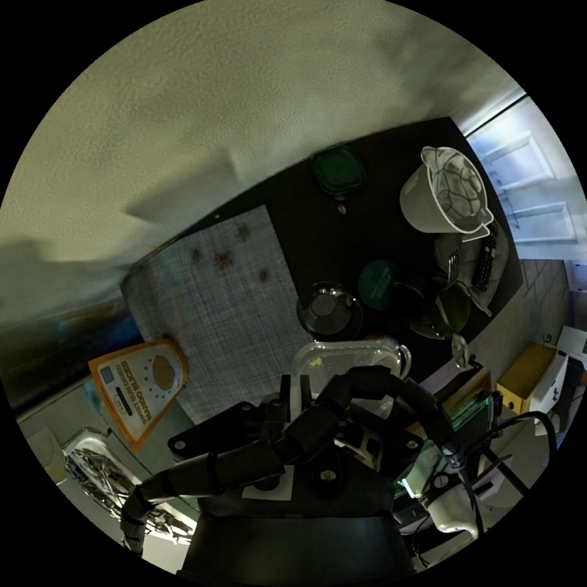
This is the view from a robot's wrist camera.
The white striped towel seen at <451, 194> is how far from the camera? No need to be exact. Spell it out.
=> Twenty-five centimetres
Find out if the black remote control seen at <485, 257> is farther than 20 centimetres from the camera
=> Yes
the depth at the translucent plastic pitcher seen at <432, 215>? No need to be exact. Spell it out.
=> Twenty-four centimetres
